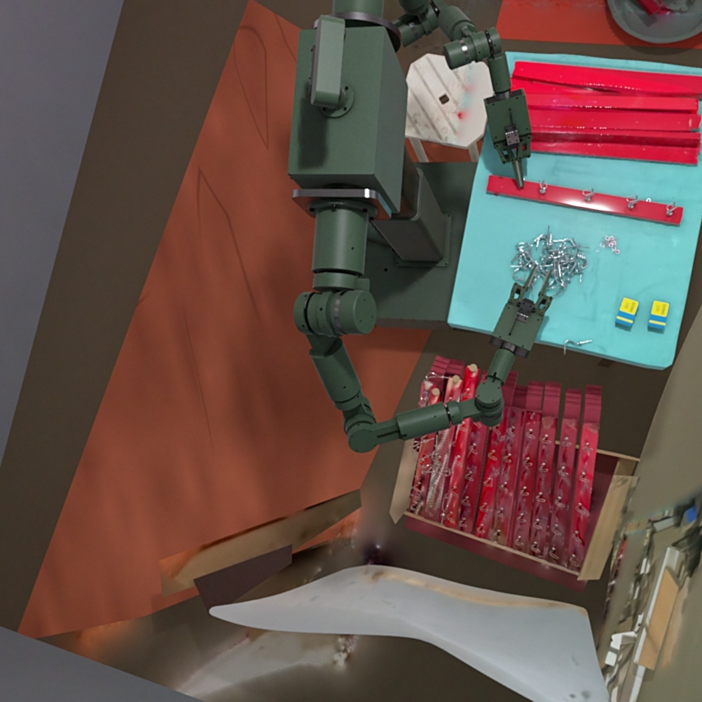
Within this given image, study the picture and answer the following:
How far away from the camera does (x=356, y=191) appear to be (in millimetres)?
1582

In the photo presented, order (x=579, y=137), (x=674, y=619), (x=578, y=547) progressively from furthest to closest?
(x=578, y=547) → (x=674, y=619) → (x=579, y=137)

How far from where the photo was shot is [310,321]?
1.64 m

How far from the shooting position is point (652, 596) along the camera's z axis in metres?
2.15

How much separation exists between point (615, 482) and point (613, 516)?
93 millimetres

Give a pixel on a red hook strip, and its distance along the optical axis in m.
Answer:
(438,462), 2.246 m

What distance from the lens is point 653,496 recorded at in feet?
7.71

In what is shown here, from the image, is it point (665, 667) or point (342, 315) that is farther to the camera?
point (665, 667)

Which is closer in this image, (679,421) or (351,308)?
(351,308)

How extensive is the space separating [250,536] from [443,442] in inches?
33.77

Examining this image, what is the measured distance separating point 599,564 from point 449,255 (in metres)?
1.09

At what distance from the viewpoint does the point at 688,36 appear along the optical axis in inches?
109.52

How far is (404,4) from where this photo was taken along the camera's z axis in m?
1.89

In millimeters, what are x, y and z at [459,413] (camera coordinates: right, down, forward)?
(239, 137, 1785)

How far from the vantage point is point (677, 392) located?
2337 mm

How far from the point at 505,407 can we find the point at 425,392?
218 millimetres

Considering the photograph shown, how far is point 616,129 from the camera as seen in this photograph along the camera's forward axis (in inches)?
75.29

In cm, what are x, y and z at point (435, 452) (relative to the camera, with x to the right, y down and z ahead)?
(23.2, 27.9, 222.6)
